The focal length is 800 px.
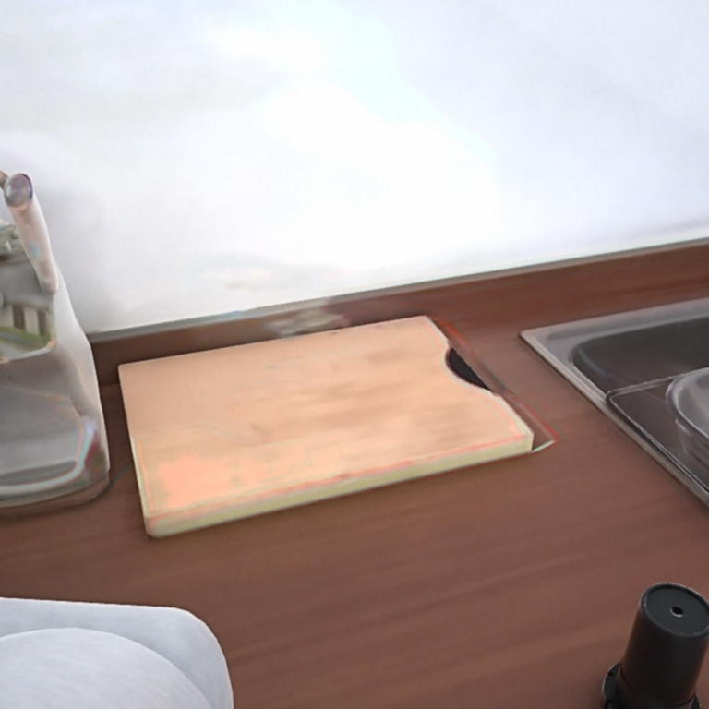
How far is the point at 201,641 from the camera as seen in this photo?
0.209m

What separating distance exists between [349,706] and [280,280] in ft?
1.526

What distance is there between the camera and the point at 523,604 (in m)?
0.573

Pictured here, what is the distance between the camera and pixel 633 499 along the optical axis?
26.42 inches

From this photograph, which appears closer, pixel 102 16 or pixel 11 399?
pixel 11 399

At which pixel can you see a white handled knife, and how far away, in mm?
(30, 210), 477 mm

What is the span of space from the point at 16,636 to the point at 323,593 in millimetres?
427

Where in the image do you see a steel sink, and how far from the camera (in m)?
[640, 333], 0.928 m

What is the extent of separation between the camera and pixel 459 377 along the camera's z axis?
79.2 cm

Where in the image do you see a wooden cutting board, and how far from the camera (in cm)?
(228, 444), 69.3 cm

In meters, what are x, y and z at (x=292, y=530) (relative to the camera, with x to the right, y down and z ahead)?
(-0.049, 0.139, 0.636)

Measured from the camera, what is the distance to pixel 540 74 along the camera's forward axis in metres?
0.843

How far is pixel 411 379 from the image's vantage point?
786 mm

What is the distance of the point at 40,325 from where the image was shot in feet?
1.831

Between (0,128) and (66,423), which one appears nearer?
(66,423)

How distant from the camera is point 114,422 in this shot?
76.0 centimetres

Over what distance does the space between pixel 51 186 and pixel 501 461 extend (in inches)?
18.66

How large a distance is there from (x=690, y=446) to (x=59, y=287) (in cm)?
58.8

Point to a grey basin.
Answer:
(684, 389)

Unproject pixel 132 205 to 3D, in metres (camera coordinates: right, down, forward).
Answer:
(-0.209, -0.141, 0.757)

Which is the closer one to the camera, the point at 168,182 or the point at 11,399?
the point at 11,399
